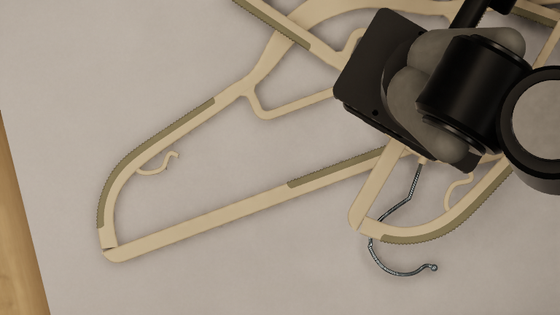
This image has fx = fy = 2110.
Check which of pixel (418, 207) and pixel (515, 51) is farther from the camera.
Pixel (418, 207).

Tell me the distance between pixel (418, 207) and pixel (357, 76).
~0.2 m.

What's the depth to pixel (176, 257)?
~1.5 m.

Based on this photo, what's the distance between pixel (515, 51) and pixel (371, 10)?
~0.3 m.

